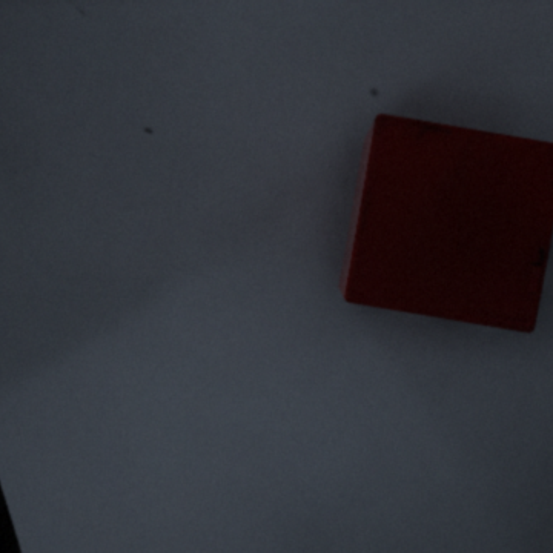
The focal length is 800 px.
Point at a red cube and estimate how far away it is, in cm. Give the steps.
Pixel: (455, 248)
Edge pixels: (352, 205), (551, 239)
Apparent span = √((551 - 352)² + (239 - 205)²) = 202 px
Physical span ≈ 5.2 cm
Depth = focal length × physical span / apparent span = 800 × 5.2 / 202 = 20.6 cm
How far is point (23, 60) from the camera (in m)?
0.252
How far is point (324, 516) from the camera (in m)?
0.258
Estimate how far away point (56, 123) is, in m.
0.253
